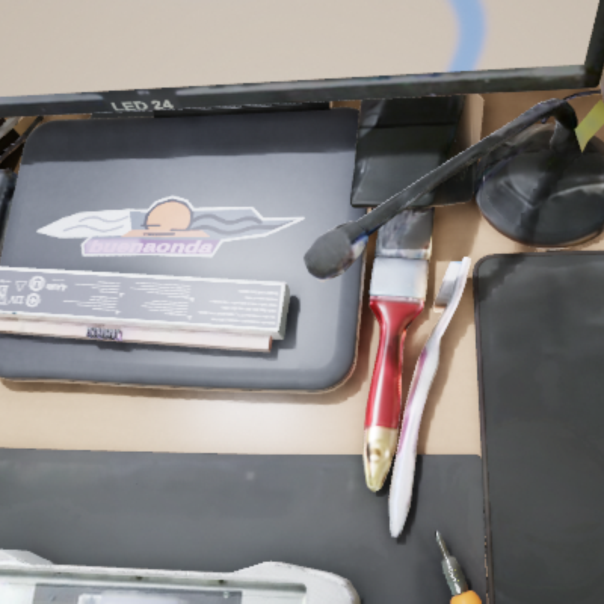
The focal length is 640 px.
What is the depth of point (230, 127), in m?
0.461
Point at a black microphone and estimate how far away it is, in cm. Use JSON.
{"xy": [529, 180], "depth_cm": 42.3}
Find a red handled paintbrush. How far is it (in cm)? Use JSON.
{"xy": [405, 274], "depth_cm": 42.5}
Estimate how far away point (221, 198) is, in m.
0.444
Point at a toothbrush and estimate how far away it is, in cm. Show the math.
Pixel: (452, 286)
Edges: (390, 526), (456, 261)
Size in the image = sqrt((456 - 390)^2 + (526 - 261)^2) = 273 px
True size: about 16.9 cm
Distance = focal length * true size / size in the image = 640 * 16.9 / 273 = 39.6 cm
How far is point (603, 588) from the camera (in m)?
0.348
